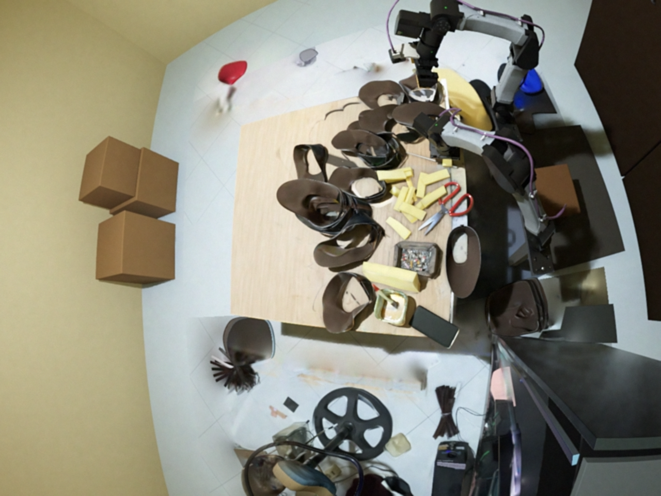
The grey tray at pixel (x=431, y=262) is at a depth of 99 cm.
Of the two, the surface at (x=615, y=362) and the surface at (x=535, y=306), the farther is the surface at (x=535, y=306).
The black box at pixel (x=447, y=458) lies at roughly 121 cm from the camera.
